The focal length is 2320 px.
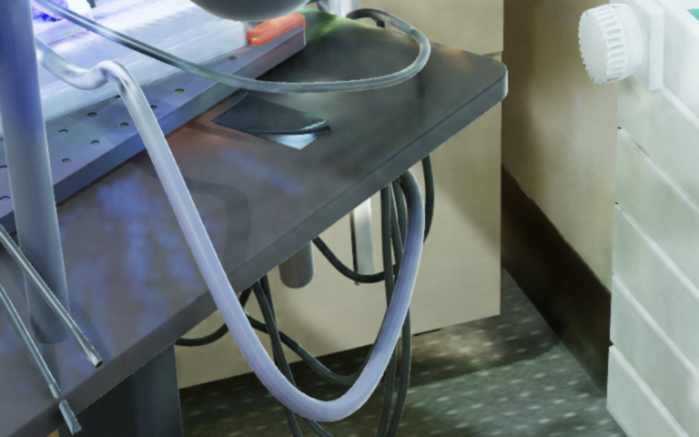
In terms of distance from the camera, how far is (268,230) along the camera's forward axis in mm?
1281

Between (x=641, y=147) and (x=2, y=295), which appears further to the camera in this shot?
(x=641, y=147)

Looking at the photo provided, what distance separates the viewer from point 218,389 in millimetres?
2439

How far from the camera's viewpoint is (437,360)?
8.095ft

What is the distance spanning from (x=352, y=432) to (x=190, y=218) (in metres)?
1.167

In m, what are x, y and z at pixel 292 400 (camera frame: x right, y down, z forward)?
(-0.030, 0.097, 1.237)

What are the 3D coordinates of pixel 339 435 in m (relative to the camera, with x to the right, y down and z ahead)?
(-0.010, 0.220, 2.360)

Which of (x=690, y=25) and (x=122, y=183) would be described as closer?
(x=122, y=183)

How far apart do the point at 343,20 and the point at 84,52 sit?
0.670ft

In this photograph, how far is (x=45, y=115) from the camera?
54.14 inches

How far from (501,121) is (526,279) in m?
0.176

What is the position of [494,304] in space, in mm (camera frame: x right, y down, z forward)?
(148, 88, 2375)

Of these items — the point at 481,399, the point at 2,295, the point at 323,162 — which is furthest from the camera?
the point at 481,399

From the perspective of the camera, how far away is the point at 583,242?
240.2 cm

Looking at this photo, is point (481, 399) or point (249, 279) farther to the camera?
point (481, 399)

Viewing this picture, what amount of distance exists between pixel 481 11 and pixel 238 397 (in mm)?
506

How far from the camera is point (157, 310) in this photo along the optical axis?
1.215m

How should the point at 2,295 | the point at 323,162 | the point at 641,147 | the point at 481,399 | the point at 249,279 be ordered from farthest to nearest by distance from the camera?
the point at 481,399 > the point at 641,147 > the point at 323,162 > the point at 249,279 > the point at 2,295

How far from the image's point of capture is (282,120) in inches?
54.76

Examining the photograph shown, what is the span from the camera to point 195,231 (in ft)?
4.000

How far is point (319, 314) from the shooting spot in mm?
2304

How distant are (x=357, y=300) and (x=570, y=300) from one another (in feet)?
0.875

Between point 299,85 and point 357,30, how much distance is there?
0.156m
